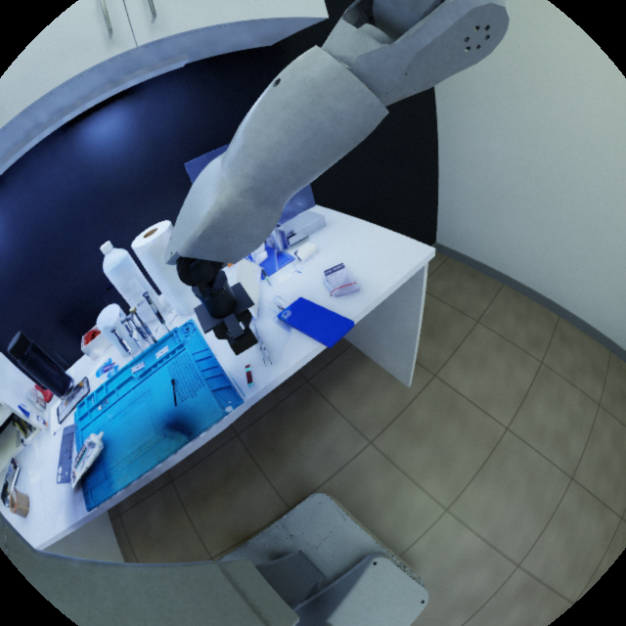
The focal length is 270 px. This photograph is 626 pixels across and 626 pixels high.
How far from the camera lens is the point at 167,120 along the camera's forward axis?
1.698ft

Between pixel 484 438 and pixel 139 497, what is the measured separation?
168.4 cm

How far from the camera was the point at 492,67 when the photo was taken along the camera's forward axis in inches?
26.85

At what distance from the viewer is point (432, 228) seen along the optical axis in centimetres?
163.1

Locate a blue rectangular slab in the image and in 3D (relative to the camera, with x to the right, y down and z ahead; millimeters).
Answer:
[304, 313], at (-17, 1, 554)

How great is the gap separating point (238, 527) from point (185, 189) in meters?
1.268

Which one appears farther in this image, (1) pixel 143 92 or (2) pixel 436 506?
(2) pixel 436 506

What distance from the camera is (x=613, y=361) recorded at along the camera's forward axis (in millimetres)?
836

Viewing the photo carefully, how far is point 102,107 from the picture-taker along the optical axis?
0.382m

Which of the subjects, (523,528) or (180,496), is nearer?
(523,528)

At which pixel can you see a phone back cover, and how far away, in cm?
(66, 470), 37.2 cm

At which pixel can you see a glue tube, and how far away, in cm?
(91, 452), 38.4 cm

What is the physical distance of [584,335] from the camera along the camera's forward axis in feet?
3.342

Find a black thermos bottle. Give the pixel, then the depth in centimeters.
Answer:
(32, 359), 43.4 centimeters

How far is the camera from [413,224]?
145.9 centimetres

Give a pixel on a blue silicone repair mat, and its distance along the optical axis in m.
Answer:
[133,413], 0.469 m

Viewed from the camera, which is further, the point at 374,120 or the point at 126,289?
the point at 126,289

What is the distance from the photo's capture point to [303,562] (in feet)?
1.703

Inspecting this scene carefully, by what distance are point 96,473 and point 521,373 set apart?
5.362 feet

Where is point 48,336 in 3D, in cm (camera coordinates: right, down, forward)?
(-81.6, 7.4, 54.3)

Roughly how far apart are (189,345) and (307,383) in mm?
809

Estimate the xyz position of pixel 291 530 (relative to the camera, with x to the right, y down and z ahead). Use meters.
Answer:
(-0.065, 0.677, 0.647)
